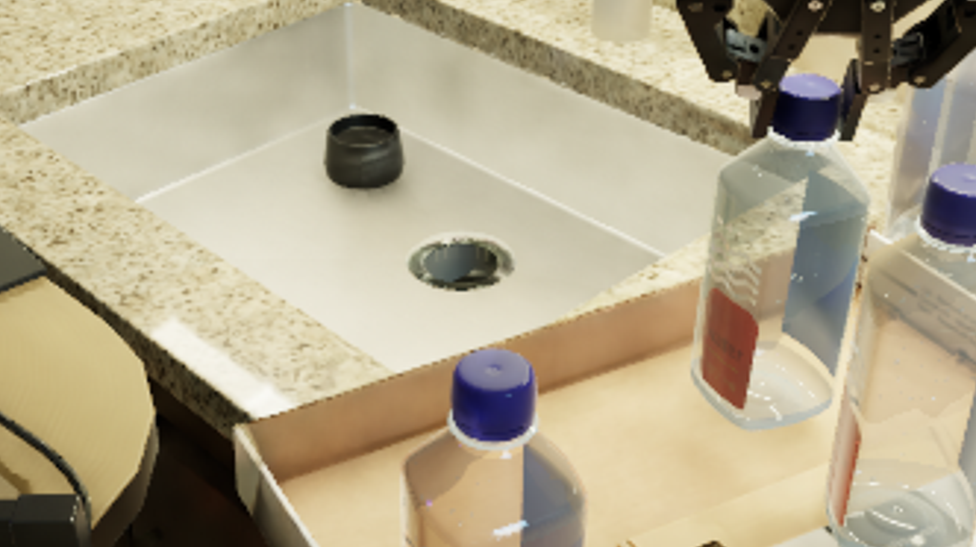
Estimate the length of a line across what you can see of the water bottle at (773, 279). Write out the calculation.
True span ≈ 7.3 cm
Edges: (703, 269), (855, 291)
Apparent span = sqrt((855 - 703)^2 + (291 - 269)^2) = 154 px
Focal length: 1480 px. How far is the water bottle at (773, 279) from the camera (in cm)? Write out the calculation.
Depth = focal length * true span / apparent span = 1480 * 7.3 / 154 = 70.2 cm
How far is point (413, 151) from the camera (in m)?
1.350
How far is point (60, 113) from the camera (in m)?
1.210
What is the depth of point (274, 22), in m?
1.316
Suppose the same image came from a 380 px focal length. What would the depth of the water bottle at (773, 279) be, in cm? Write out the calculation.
Depth = focal length * true span / apparent span = 380 * 7.3 / 154 = 18.0 cm
